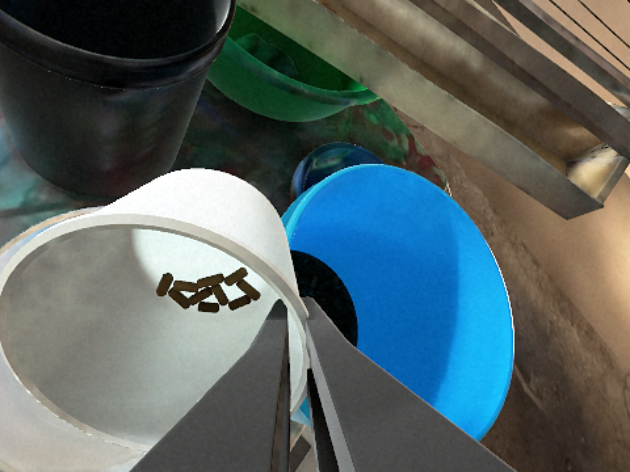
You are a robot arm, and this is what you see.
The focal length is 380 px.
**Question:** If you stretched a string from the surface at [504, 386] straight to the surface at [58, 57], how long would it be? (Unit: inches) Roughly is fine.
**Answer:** 13 in

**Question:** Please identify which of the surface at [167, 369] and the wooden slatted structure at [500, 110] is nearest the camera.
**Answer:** the surface at [167, 369]

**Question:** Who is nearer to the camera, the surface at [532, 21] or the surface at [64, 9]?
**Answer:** the surface at [64, 9]

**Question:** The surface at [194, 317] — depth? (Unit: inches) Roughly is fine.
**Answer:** 6 in

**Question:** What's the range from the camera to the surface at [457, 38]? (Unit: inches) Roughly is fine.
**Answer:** 18 in

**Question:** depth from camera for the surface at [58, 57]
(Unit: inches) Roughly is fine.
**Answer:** 8 in

